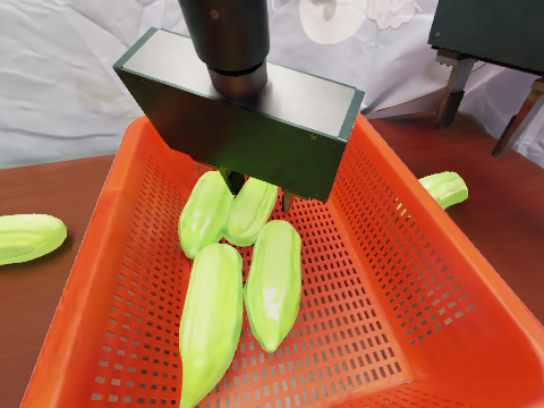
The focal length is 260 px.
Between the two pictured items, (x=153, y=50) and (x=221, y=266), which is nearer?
(x=153, y=50)

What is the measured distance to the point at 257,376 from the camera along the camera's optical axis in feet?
0.692

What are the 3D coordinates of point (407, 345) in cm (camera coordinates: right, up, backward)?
(11.9, -12.3, -21.1)

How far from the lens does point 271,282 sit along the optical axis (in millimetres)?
215

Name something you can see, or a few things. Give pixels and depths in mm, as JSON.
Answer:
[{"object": "red plastic basket", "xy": [489, 374], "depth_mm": 144}, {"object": "green bitter melon", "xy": [271, 324], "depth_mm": 200}]

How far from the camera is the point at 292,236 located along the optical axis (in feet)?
0.834

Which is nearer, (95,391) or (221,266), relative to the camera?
(95,391)

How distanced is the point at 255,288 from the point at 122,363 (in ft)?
0.311

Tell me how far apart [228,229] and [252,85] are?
15.6 centimetres

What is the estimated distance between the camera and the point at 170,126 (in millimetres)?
207

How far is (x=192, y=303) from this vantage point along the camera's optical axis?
212 mm

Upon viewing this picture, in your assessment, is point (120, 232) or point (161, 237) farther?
point (161, 237)

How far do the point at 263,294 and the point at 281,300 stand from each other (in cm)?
1.6

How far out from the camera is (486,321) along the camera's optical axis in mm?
150

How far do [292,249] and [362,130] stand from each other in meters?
0.160

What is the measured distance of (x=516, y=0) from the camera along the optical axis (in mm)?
179

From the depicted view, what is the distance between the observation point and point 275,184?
220mm

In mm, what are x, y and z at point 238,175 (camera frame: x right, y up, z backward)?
(-35, 33, -295)
